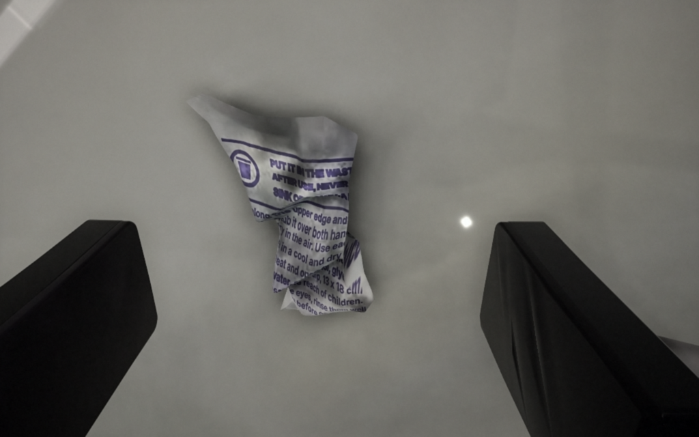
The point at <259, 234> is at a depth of 103 millimetres.
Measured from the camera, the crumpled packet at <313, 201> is 87 millimetres away.
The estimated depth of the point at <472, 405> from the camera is 127 millimetres.
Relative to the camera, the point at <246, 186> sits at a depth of 87 millimetres.
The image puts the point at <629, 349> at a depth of 39 millimetres.
